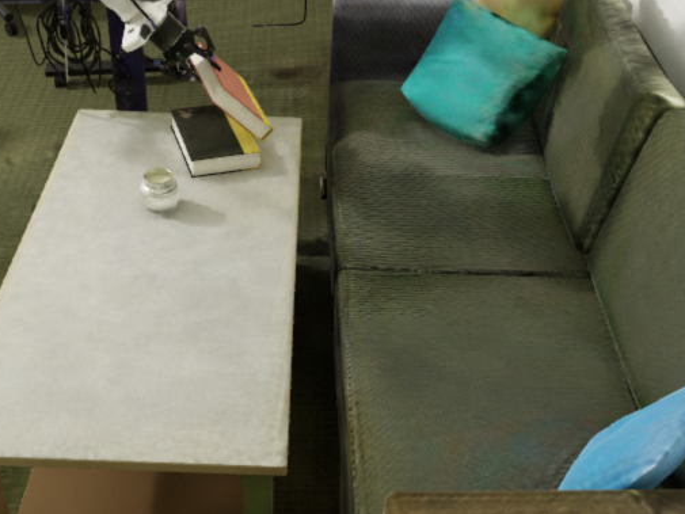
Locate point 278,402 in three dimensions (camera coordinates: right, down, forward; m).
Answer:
(-0.106, 0.241, 1.528)

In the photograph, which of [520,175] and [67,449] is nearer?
[67,449]

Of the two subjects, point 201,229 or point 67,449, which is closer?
point 67,449

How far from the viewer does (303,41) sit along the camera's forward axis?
12.245 ft

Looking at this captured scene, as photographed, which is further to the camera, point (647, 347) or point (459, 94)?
point (459, 94)

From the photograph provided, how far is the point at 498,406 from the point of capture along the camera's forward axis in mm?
1613

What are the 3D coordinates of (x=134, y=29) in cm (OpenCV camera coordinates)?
(-43.3, -47.6, 192.9)

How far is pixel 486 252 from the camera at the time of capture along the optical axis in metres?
2.007

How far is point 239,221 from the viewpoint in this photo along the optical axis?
1.935 m

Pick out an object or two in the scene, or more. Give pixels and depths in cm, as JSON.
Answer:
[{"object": "blue pillow", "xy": [674, 426], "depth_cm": 124.1}, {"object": "book", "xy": [204, 143], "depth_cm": 209.3}, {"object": "teal pillow", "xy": [478, 50], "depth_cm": 223.5}]

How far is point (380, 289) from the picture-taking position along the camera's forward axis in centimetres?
189.8

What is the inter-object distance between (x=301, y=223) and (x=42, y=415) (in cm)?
134.9

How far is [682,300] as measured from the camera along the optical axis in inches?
61.53

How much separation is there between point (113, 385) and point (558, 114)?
48.86 inches

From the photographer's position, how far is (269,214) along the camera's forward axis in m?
1.961

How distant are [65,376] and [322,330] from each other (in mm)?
904

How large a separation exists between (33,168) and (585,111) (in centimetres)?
171.3

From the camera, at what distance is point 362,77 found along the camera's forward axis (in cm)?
260.2
